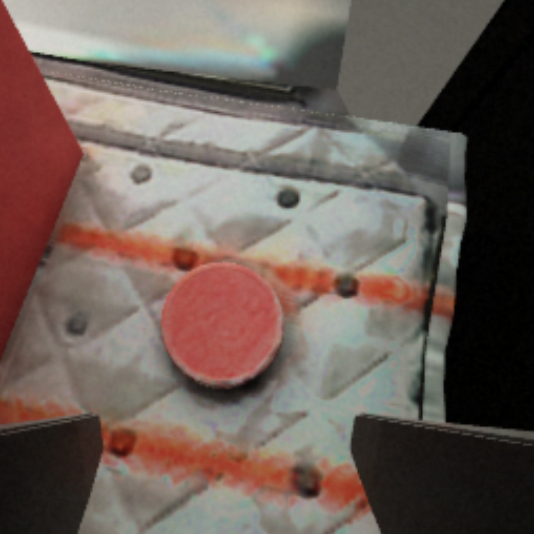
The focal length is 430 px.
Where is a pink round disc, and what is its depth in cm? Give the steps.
Location: (215, 347)
Edges: (221, 262), (221, 388)
Span in pixels = 388 − 262 = 126 px
Actual span ≈ 4.4 cm
Distance = focal length × actual span ÷ span in pixels = 430 × 4.4 ÷ 126 = 15.0 cm
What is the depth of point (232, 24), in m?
0.25
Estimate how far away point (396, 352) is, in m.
0.15
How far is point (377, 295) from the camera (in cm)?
16.3
